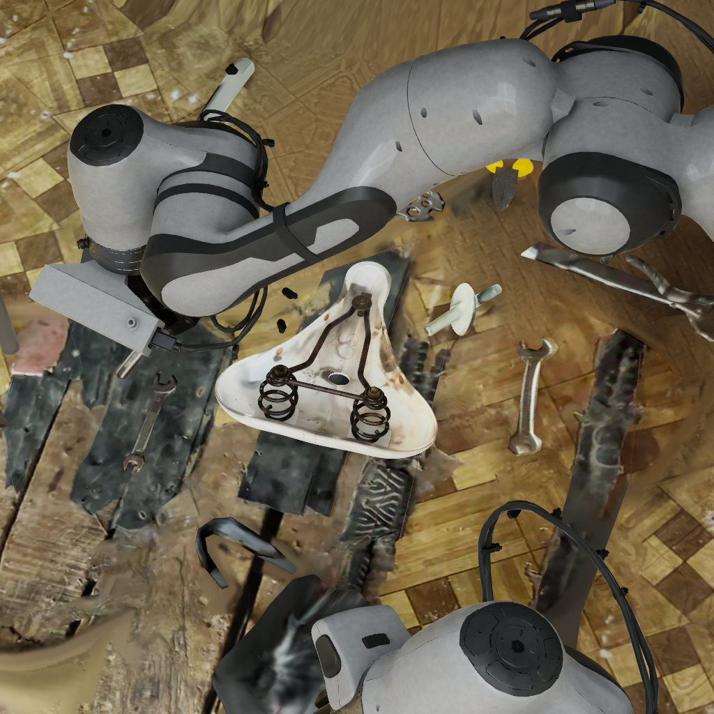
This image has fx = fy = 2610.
Give me the range from the camera to pixel (300, 641). I need it in cm. Just the number. 253
What's the 3D distance the black tyre tread strip near (372, 528) to the white bicycle seat near (382, 414)? I need it in cm. Just the number. 14
Depth estimate for the curved metal bars near (695, 316), please. I need it in cm. Just the number. 282
